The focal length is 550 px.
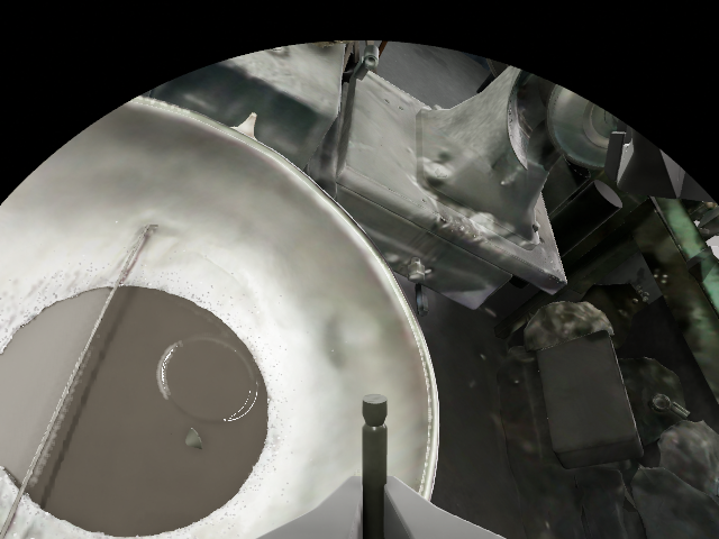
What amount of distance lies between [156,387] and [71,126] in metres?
0.342

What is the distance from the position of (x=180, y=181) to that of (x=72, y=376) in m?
0.147

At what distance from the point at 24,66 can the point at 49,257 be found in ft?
1.185

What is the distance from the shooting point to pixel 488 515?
1.583 m

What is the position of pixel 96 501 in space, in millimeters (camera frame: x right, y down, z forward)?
(-132, 116, 277)

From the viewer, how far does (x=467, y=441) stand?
5.646 ft

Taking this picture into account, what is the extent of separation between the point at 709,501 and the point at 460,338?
2.919ft

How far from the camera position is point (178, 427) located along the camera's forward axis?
1.059 ft

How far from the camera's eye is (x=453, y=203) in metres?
0.632

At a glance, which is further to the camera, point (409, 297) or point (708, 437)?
point (409, 297)

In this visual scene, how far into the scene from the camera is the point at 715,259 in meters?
1.424

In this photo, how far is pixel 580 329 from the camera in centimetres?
180.8

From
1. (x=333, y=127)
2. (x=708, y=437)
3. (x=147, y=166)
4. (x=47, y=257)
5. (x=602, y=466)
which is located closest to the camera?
(x=47, y=257)

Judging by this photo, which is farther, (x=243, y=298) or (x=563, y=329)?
(x=563, y=329)

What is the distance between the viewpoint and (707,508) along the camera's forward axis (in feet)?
4.321

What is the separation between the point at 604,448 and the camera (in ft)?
5.010

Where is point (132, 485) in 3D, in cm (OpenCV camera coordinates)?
(-11.9, 11.3, 29.1)

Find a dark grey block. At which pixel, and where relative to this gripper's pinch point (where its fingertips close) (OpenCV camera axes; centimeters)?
(599, 395), offset (68.7, 31.2, 147.2)
